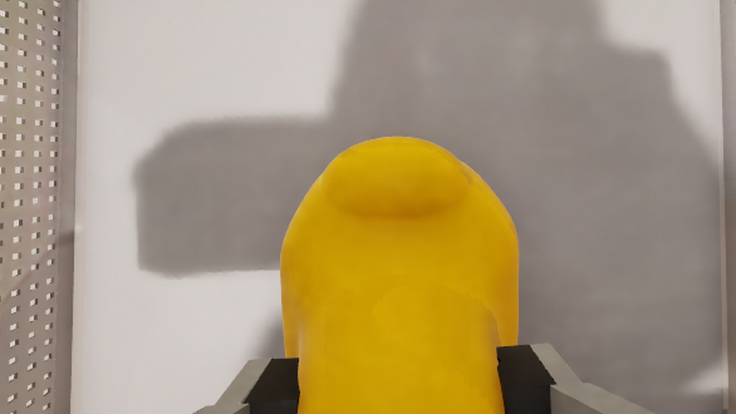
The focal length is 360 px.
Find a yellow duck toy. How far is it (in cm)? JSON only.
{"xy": [354, 265], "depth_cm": 7.9}
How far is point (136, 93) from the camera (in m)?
0.131
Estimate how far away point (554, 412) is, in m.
0.065
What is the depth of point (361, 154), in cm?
8.0
